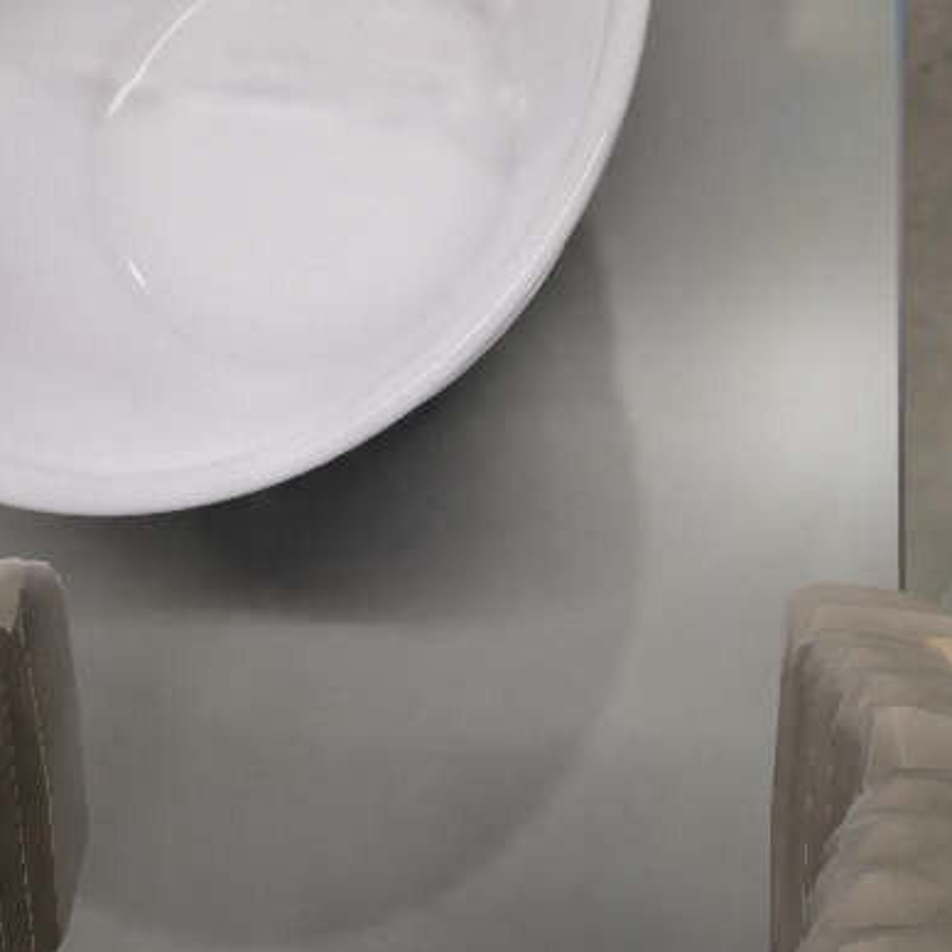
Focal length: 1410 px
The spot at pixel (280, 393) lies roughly 100mm from the fingertips.
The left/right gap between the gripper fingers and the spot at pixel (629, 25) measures 20mm to the right.
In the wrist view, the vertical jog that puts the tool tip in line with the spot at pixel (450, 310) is 18mm up.
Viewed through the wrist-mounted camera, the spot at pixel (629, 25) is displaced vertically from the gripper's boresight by 57mm up.
